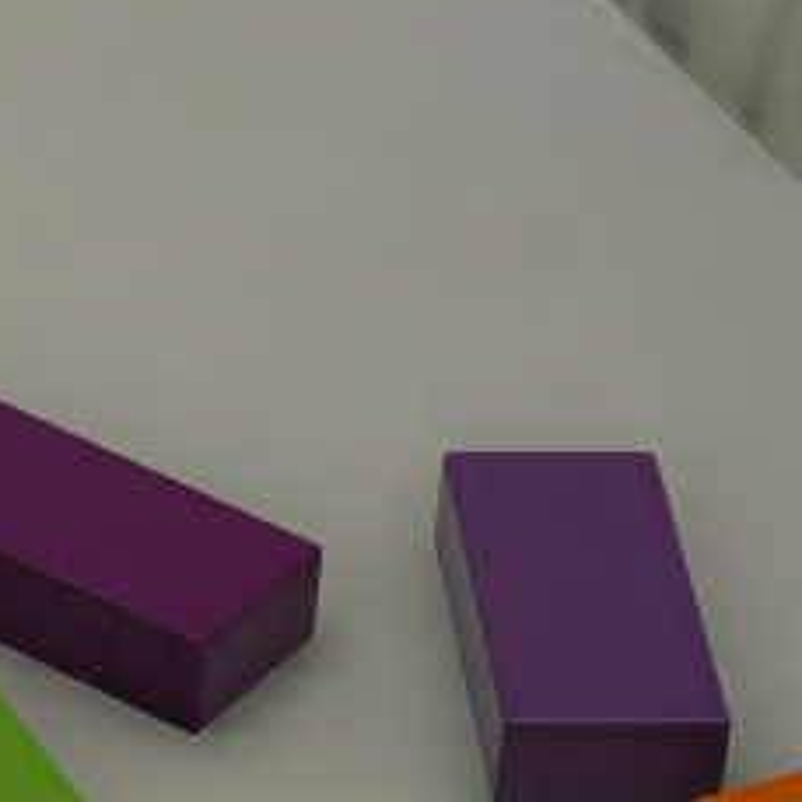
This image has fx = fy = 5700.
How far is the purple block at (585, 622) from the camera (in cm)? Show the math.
Actual size ≈ 3.0 cm
Opposite edges: (459, 651), (696, 598)
Size in pixels = √((696 − 459)² + (651 − 598)²) = 243 px
Distance from the camera = focal length × actual size ÷ size in pixels = 5700 × 3.0 ÷ 243 = 70.4 cm
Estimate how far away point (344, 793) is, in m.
0.70
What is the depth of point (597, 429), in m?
0.77
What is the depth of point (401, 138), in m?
0.83
